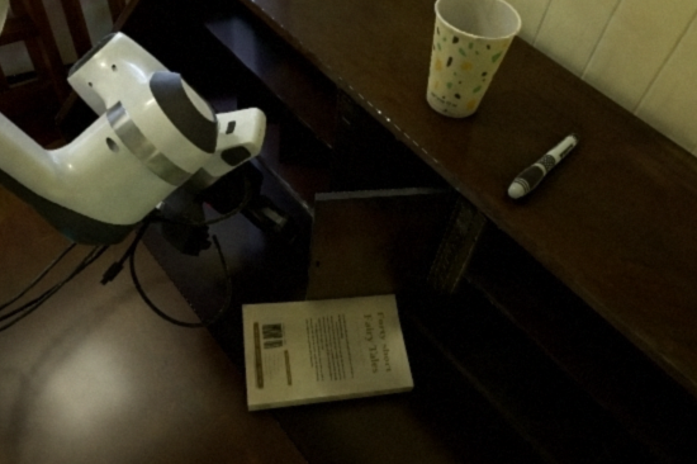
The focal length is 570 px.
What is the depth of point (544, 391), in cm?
72.8
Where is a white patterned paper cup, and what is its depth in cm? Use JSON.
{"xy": [463, 77], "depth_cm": 59.6}
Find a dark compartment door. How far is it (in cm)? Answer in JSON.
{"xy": [371, 264], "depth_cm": 69.5}
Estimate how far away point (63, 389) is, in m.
0.681
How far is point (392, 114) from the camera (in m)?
0.636
